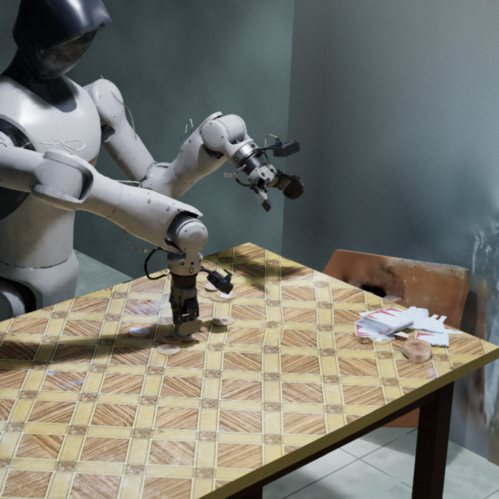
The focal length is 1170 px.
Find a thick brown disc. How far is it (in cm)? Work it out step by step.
Pixel: (414, 347)
Endpoints: (401, 350), (431, 350)
Size in pixels = 431 - 401 = 30 px
Physical size: about 6.8 cm
Depth = focal length * physical size / size in pixels = 1170 * 6.8 / 30 = 265.2 cm
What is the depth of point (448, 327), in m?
2.830
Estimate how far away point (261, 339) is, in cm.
274.1
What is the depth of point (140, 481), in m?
2.177
